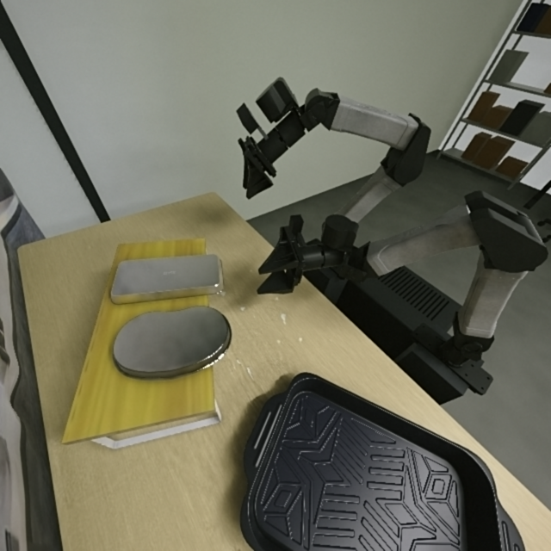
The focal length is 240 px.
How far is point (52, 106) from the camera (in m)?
0.989
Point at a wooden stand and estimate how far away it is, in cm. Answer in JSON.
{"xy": [98, 414], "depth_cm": 34.6}
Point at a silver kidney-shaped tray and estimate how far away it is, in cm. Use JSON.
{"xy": [202, 346], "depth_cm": 40.5}
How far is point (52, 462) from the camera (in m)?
0.431
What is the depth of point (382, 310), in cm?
85.9
